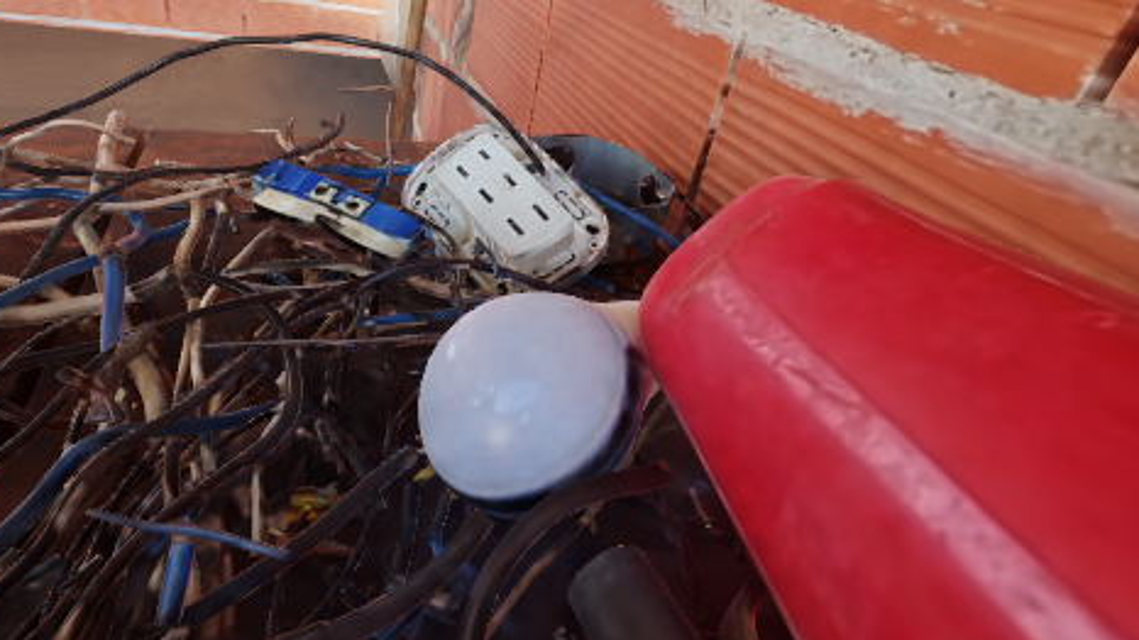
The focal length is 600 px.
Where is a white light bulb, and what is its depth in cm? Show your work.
Position in the image: (548, 404)
Opposite edges: (513, 294), (558, 490)
Apparent span = sqrt((558 - 513)**2 + (490 - 294)**2) = 201 px
Physical span ~ 5.4 cm
Depth = focal length * physical span / apparent span = 600 * 5.4 / 201 = 16.1 cm
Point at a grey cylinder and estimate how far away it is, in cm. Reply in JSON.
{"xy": [617, 604], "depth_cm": 14.8}
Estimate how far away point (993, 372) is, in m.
0.096
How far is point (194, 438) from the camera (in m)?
0.179
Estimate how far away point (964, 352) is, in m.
0.101
